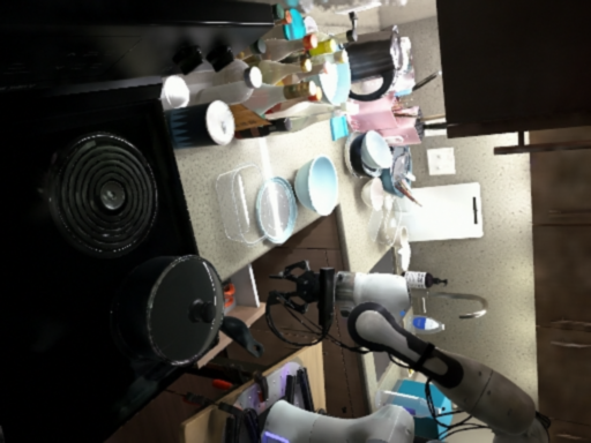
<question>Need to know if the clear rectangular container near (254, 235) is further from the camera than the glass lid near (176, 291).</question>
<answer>yes</answer>
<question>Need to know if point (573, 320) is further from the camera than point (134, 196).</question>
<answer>yes</answer>
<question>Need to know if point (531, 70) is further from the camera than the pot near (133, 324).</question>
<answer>no</answer>
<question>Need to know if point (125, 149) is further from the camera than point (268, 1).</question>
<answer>no</answer>
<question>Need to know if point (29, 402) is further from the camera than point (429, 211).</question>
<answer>no</answer>
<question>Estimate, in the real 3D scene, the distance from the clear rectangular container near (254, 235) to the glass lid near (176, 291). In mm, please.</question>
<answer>420 millimeters</answer>
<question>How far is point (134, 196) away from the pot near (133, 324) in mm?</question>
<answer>228 millimeters</answer>
